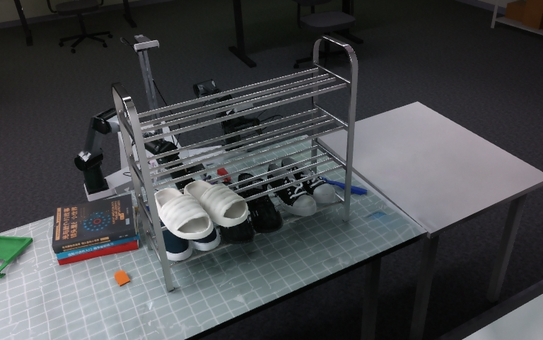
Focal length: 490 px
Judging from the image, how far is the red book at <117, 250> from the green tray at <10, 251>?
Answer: 0.37 metres
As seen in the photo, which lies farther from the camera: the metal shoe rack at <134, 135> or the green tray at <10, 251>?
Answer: the green tray
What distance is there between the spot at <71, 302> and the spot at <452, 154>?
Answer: 1.56 metres
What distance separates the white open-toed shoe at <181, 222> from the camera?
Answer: 1.34 metres
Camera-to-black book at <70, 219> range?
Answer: 1.64 metres
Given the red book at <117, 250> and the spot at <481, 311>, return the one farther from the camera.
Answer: the spot at <481, 311>
